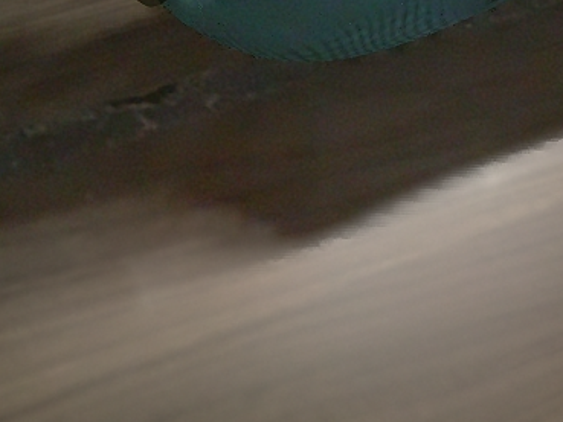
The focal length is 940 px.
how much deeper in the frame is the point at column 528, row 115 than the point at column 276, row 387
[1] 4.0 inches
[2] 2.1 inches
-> [2] 2.1 inches
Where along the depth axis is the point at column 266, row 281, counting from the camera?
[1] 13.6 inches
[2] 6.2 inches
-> [1] 13.6 inches
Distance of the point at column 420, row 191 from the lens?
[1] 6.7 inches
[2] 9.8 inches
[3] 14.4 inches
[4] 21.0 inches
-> [3] 14.4 inches
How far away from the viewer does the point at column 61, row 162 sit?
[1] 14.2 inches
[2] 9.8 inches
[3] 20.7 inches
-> [1] 14.2 inches
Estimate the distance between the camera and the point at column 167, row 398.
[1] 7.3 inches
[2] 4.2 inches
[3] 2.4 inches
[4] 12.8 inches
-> [4] 12.8 inches
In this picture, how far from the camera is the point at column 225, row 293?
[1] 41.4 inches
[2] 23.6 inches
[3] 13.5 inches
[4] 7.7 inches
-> [3] 13.5 inches
